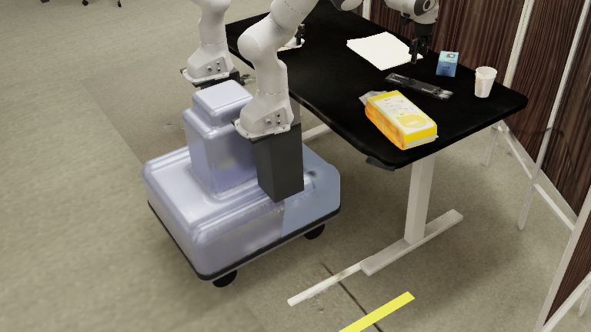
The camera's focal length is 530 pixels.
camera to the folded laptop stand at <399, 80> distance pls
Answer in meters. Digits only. 2.15
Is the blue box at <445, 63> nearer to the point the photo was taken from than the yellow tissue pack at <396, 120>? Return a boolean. False
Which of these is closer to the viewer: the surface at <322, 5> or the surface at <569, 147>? surface at <569, 147>
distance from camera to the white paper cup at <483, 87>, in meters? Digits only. 2.00
